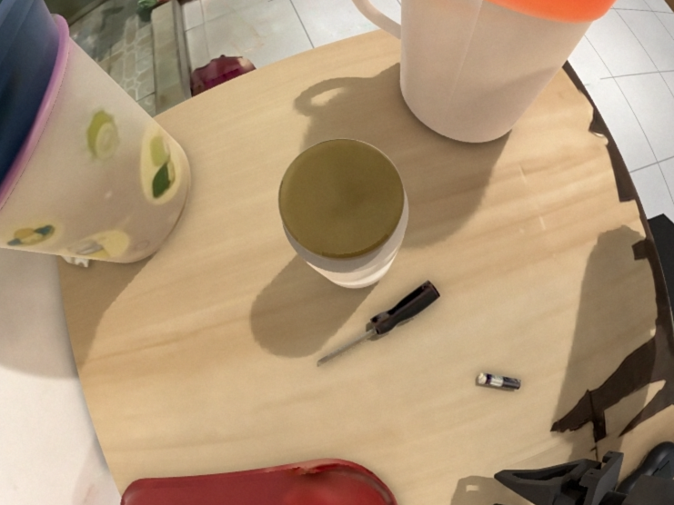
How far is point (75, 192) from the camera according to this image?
7.79 inches

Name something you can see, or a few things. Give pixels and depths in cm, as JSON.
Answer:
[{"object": "tall translucent container", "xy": [133, 169], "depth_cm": 25.0}]

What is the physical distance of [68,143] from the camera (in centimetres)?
17.4

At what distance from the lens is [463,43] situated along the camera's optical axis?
0.653ft

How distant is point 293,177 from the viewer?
0.184 m

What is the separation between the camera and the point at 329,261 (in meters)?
0.191

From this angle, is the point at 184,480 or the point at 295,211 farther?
the point at 184,480

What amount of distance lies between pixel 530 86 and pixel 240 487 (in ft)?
1.438

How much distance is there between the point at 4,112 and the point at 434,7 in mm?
263

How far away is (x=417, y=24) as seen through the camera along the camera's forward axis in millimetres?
219

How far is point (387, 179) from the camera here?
0.586 ft

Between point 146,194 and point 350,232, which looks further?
point 146,194

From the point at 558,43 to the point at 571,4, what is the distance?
4.5cm

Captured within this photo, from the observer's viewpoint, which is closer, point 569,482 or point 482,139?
point 569,482

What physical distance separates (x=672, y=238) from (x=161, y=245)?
1305 mm

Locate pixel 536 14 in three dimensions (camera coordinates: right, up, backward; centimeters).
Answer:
(11.3, 13.2, -14.5)

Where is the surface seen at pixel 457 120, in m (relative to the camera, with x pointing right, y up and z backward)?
(0.111, 0.120, -0.296)

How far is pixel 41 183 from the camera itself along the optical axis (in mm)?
165
